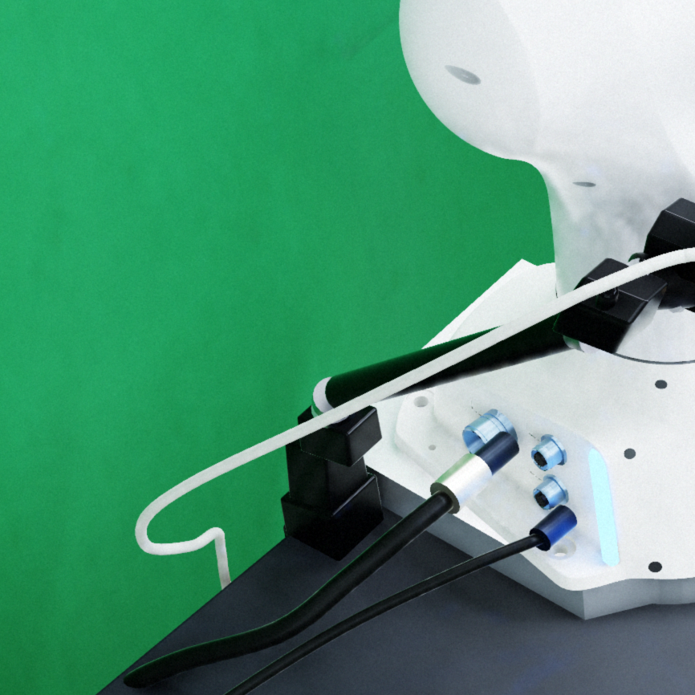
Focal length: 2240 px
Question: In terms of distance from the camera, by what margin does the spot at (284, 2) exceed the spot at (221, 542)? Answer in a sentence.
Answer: Along the optical axis, the spot at (284, 2) is offset behind the spot at (221, 542) by 0.40 meters.

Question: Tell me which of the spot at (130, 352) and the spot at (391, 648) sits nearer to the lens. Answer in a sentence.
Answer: Of the spot at (130, 352) and the spot at (391, 648), the one in front from the camera's view is the spot at (391, 648).

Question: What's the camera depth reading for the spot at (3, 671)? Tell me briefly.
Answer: The spot at (3, 671) sits 1.63 meters from the camera.

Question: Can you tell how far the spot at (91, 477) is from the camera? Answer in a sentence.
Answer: The camera is separated from the spot at (91, 477) by 1.64 meters.

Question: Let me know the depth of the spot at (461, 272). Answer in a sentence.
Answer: Seen from the camera, the spot at (461, 272) lies at a depth of 1.95 meters.

